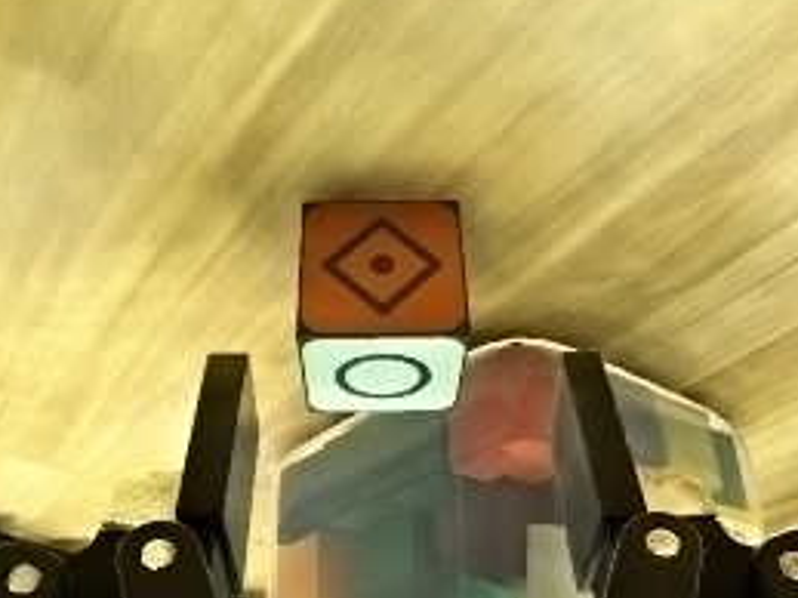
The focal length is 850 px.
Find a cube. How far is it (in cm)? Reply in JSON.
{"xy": [371, 312], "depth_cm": 14.3}
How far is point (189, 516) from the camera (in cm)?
11.5
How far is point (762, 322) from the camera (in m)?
0.198
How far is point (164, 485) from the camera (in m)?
0.122
